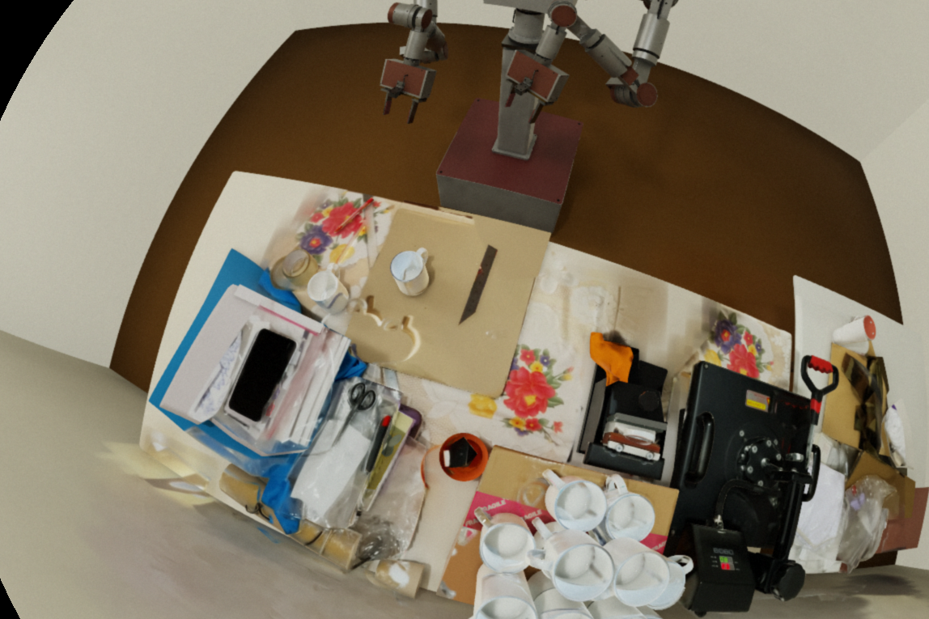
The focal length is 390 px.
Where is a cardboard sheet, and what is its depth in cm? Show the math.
Pixel: (413, 324)
Opposite edges: (370, 270), (525, 318)
Size in the image = √((525 - 370)² + (318 - 270)²) = 162 px
True size ≈ 42.5 cm
Depth = focal length · true size / size in the image = 390 · 42.5 / 162 = 102.3 cm
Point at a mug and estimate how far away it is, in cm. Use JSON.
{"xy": [404, 270], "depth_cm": 95.3}
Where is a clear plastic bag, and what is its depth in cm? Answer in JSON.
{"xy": [324, 499], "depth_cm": 73.5}
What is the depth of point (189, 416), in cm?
61.3
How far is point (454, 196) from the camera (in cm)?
170.8
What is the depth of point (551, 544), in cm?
48.7
